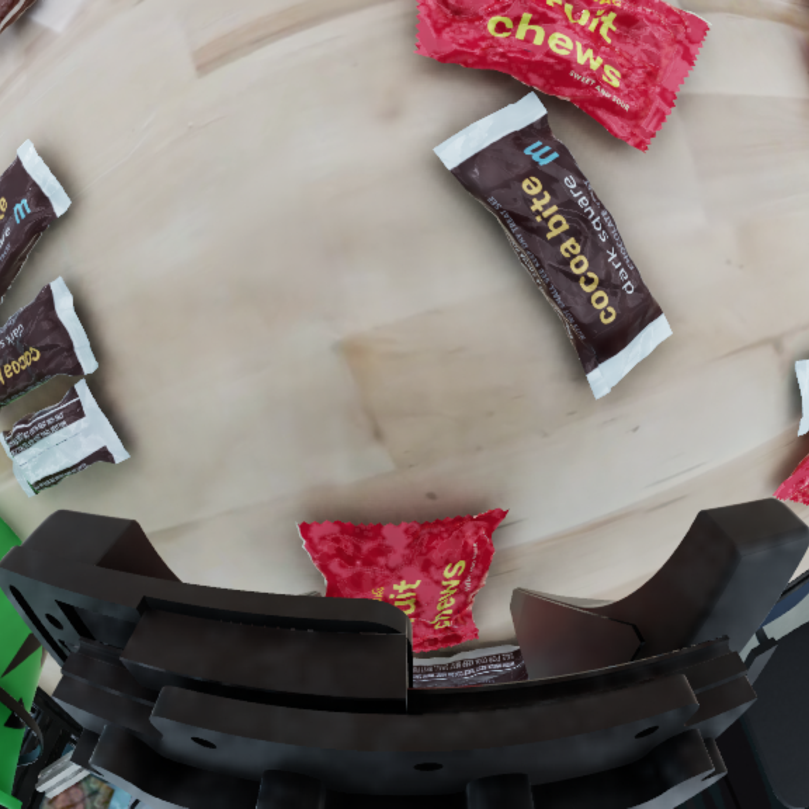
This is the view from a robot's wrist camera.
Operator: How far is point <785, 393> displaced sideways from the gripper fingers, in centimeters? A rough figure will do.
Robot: 15 cm to the right
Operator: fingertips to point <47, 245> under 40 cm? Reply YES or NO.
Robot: YES
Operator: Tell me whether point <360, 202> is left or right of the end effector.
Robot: Left
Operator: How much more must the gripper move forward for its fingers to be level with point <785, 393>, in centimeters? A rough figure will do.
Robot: ~1 cm
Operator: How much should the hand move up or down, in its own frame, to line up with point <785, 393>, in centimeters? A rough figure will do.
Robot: 8 cm up
